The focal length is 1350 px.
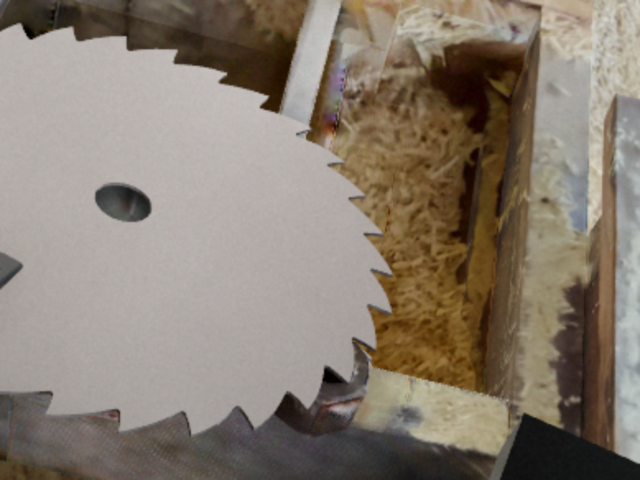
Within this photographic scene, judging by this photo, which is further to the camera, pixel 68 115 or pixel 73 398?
pixel 68 115

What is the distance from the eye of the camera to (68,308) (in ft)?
2.14

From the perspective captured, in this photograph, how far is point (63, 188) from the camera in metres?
0.71

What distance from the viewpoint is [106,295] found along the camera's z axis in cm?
66.7

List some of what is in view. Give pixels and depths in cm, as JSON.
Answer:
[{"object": "grey circular saw blade", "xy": [288, 265], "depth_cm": 73.0}]

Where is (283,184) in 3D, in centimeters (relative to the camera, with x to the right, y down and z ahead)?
(-2.1, -3.2, 78.0)

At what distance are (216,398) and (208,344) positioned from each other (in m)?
0.03

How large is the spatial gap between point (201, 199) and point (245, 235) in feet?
0.11

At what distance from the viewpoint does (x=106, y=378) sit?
628 mm

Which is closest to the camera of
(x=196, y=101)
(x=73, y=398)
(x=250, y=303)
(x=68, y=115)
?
(x=73, y=398)

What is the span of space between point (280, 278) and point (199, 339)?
7.1cm

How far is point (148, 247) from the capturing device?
2.302ft

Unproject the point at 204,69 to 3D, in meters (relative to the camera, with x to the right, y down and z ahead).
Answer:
(-0.071, -0.105, 0.836)

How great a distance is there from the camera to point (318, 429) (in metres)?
0.70

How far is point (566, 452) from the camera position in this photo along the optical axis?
1.090ft

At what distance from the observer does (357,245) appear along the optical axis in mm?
763

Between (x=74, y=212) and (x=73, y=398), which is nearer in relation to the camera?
(x=73, y=398)

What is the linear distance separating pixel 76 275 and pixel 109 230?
0.04 metres
